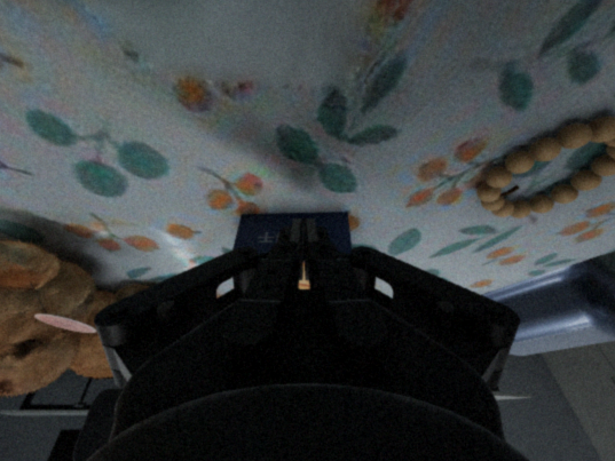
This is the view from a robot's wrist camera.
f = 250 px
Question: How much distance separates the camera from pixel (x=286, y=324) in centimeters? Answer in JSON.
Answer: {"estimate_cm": 7}

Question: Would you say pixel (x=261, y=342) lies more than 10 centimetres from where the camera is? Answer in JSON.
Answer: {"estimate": false}

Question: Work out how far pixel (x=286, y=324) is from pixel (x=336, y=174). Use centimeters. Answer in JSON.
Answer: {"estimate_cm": 13}

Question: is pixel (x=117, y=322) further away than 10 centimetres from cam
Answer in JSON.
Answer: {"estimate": false}

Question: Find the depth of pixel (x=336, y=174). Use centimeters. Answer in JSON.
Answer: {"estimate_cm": 18}

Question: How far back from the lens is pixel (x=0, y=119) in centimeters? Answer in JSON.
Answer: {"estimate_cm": 13}

